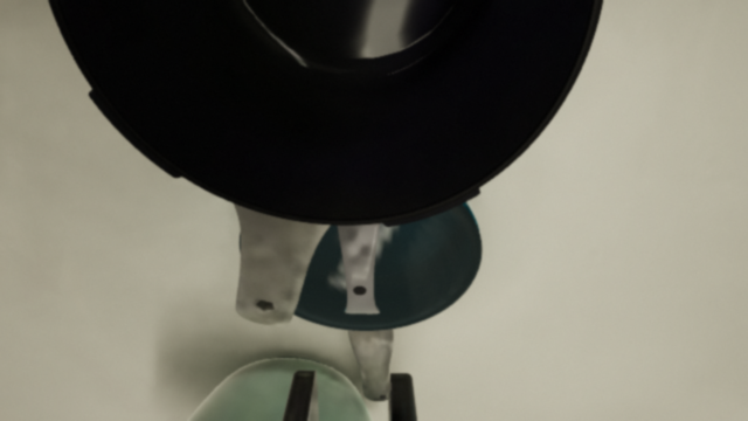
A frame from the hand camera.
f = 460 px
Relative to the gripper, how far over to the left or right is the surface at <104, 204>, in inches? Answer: 5.2 to the left
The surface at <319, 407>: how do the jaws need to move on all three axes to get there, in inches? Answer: 1.0 to the left, 3.9 down and 3.9 forward
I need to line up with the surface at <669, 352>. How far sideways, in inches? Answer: 8.3 to the right
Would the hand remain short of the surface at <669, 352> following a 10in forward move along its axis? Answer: nope
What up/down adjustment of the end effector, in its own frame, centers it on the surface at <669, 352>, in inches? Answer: 3.8 down
